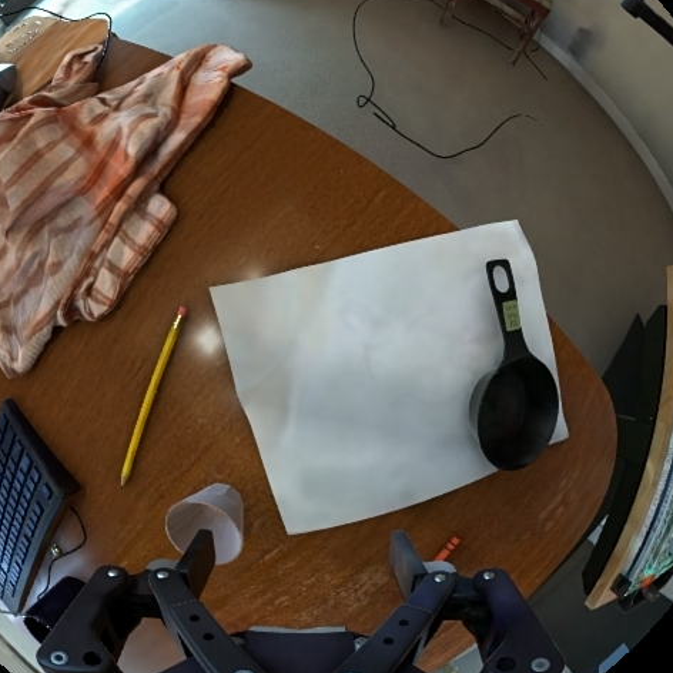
Looking at this photo, would you say the wooden chair seen at (533,29) is nearer to the camera than the black keyboard seen at (13,466)? Return a boolean.
False
How much distance separates the camera from the striped cloth seen at (47,154)? I need it in cm.
16.0 cm.
Tell me how far it is between the striped cloth seen at (47,154) and the black keyboard seen at (13,466). I need it in cm.
32.3 cm.
Is the black measuring cup seen at (531,409) farther from the camera than the point at (424,168), or is it the other way around?
The point at (424,168).
Which one is less deep in the scene, the yellow pencil seen at (139,427) or the point at (432,119)?
The yellow pencil seen at (139,427).
Who's closer to the camera, the point at (405,181) or the point at (96,499)?
The point at (96,499).
Give an estimate of the distance between the wooden chair seen at (533,29) and the yellow pencil seen at (139,427). I need it in cm.
197.7 cm.
Roughly how far is the black measuring cup seen at (531,409) from the point at (342,233) in the actual scene? I need it in cm.
22.5 cm.
